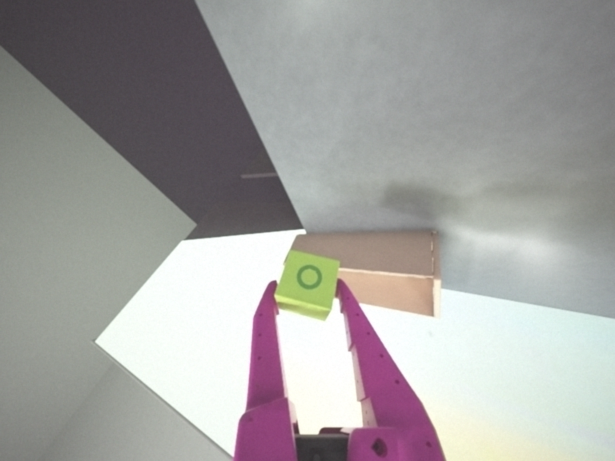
how far apart point (245, 126) and the green cube @ (313, 276)
(in centimeters) Roughly is fine. Just the number.
115

Which of the green cube @ (313, 276) and point (245, 126) is at the front, depth-wise?
green cube @ (313, 276)

Can you tell me which is farther away, point (266, 189) or point (549, 82)?
point (266, 189)

which is deeper point (529, 106) or point (205, 178)
point (205, 178)

Can you measure point (437, 440) to point (205, 178)? (in centimeters) Roughly is fine. Just the number.
177

Tell me if point (198, 146) is beyond 85 cm from the camera. Yes or no?
yes

